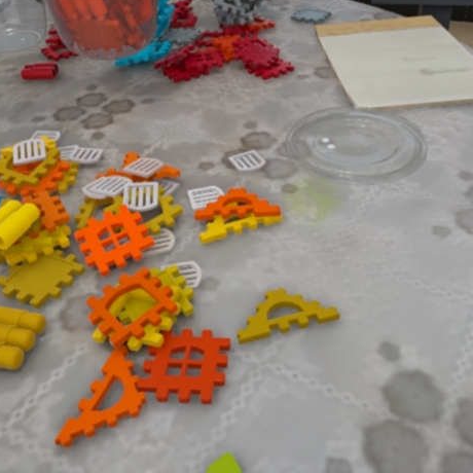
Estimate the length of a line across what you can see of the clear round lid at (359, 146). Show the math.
Physical span: about 14.2 cm
Edges: (285, 146), (427, 146)
Span in pixels = 427 - 285 = 142 px
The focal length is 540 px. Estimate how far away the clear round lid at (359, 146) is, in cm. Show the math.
Distance from the camera = focal length * physical span / span in pixels = 540 * 14.2 / 142 = 54.0 cm
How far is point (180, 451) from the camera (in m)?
0.314
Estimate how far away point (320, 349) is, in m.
0.367
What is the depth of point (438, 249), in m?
0.439
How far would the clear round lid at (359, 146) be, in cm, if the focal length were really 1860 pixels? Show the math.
Distance from the camera = focal length * physical span / span in pixels = 1860 * 14.2 / 142 = 186.0 cm
